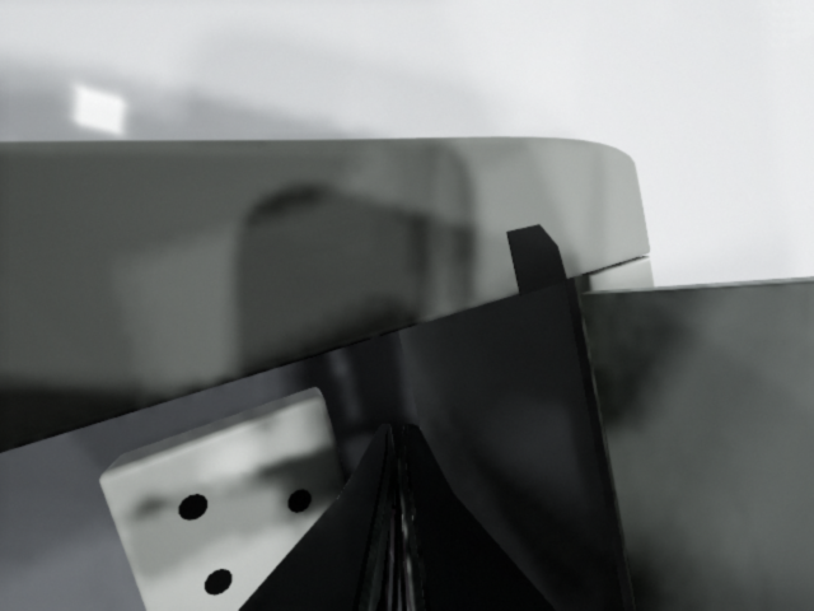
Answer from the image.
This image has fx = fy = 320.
Question: Approach-axis distance from fingertips to pixel [810, 59], please. Answer in centimeters.
Answer: 0.7 cm

Question: Along the gripper's pointing direction, would pixel [350, 374] lie beyond a 3 cm advance? Return a boolean.
Answer: false

Question: In the gripper's frame of reference, is pixel [350, 374] up or down from the jaws' axis, and how much, in centimeters?
Answer: up 1.5 cm

Question: How far across, left or right, is pixel [350, 374] from the jaws, in centimeters?
Answer: left 1.4 cm

Question: Determine the left-right offset of pixel [810, 59] from the fingertips. Answer in centimeters.
Answer: right 8.9 cm

